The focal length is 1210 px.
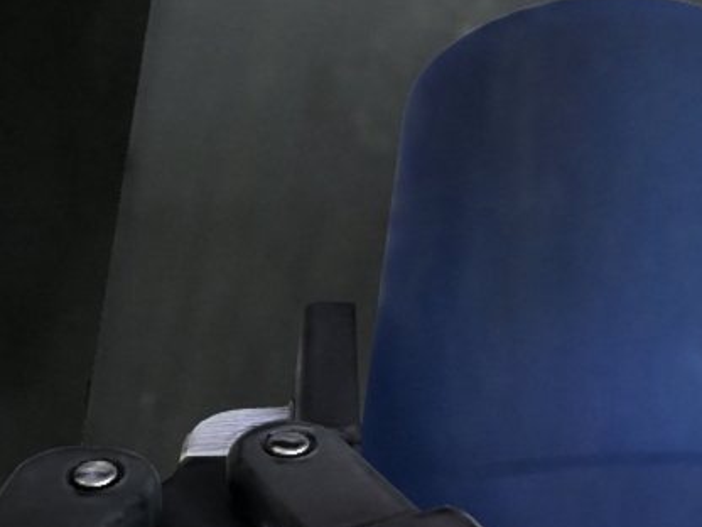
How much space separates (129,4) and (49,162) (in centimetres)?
14.8

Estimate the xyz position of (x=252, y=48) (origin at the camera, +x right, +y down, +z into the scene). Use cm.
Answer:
(-1.9, -4.0, 22.7)

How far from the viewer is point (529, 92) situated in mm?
152

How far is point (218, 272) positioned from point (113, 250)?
0.069ft

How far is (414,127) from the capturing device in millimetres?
168

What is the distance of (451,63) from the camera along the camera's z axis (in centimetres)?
16.4

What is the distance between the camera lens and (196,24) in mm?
226

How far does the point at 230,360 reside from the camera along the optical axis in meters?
0.24

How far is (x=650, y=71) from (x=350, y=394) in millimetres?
55

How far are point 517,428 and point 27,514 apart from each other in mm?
51

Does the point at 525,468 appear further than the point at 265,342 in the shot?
No

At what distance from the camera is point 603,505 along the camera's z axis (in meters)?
0.12

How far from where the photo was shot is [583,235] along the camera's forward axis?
5.43 inches

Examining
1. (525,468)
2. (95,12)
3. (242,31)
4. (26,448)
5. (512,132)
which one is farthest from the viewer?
(26,448)

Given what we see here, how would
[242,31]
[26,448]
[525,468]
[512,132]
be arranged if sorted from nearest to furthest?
[525,468], [512,132], [242,31], [26,448]

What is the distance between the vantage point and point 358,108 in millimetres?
229

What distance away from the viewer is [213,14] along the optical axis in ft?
0.74

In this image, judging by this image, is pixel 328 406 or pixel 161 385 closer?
pixel 328 406

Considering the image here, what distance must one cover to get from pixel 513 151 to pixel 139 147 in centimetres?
10.4

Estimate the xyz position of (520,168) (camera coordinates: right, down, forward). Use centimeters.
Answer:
(2.0, -1.1, 14.6)

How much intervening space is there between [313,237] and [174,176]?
29 mm

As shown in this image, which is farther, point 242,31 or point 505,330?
point 242,31

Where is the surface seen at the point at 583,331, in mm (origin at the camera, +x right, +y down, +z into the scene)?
(25, 7, 131)
